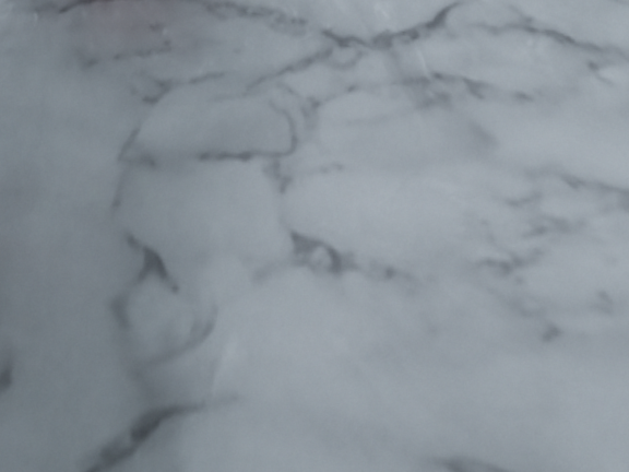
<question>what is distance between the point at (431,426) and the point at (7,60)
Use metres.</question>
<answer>0.149 metres</answer>
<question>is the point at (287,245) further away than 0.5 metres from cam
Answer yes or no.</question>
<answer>no</answer>
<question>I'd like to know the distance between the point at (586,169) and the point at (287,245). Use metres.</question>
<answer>Around 0.082 metres, point to point.</answer>
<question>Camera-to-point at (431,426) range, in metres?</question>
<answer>0.199 metres from the camera.</answer>
